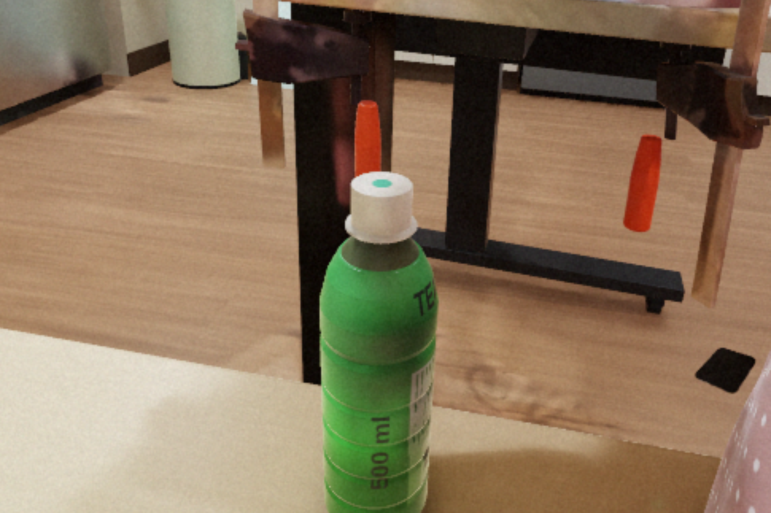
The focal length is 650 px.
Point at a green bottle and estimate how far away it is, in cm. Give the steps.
Position in the image: (380, 369)
Endpoints: (321, 387), (433, 387)
Span in pixels = 433 - 321 = 112 px
True span ~ 6.0 cm
Distance from the camera = focal length * true span / span in pixels = 650 * 6.0 / 112 = 34.8 cm
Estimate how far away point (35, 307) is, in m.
1.279
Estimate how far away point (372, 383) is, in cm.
32.2
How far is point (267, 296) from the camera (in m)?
1.359
